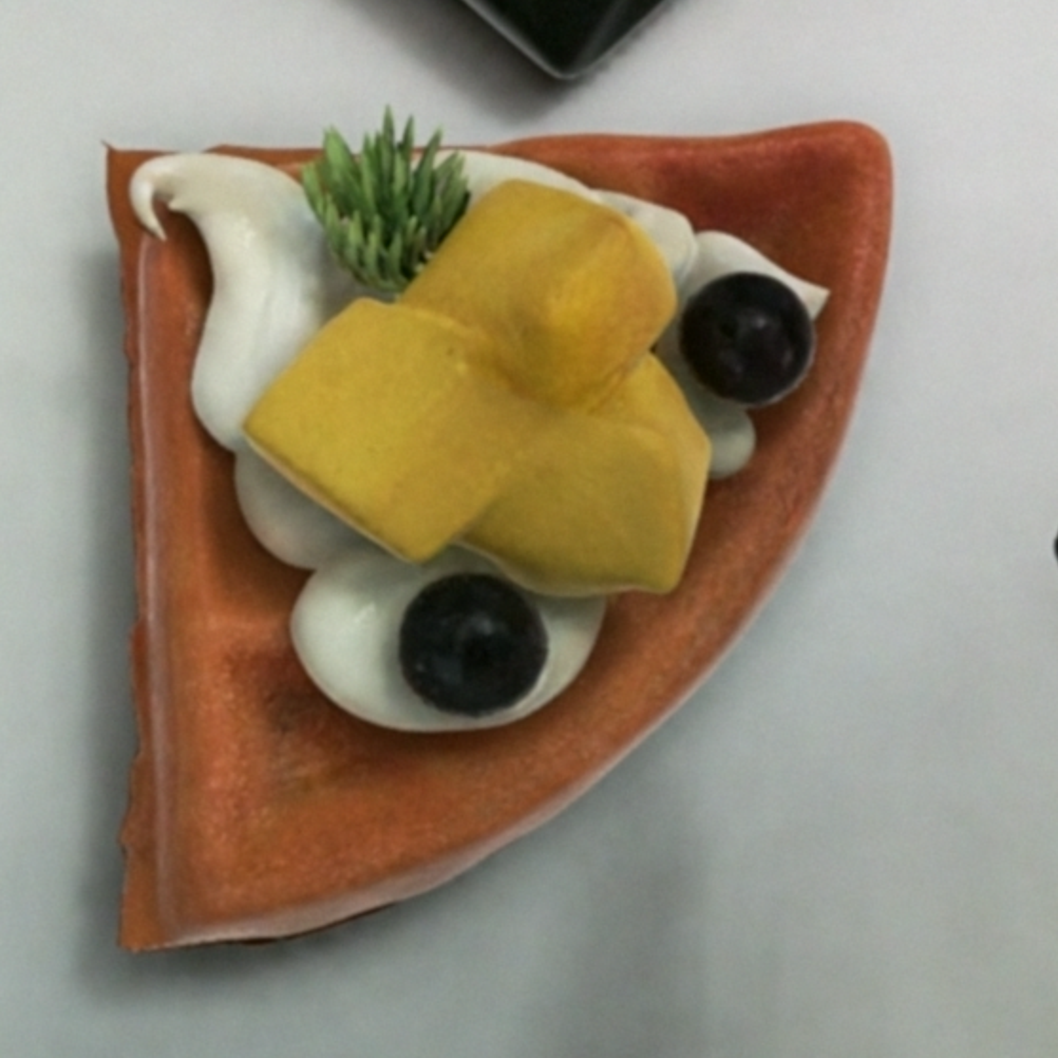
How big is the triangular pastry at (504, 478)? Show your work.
Real size ≈ 6.7 cm
Endpoints: (497, 144), (512, 843)
Size in the image = √((512 − 497)² + (843 − 144)²) = 699 px
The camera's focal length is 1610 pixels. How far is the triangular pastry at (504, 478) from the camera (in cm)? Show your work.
Distance = focal length × real size / size in the image = 1610 × 6.7 / 699 = 15.4 cm
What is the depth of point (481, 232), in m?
0.143
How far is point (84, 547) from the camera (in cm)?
19.1
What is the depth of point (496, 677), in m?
0.138
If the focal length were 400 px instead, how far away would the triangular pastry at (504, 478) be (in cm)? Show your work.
Distance = focal length × real size / size in the image = 400 × 6.7 / 699 = 3.8 cm
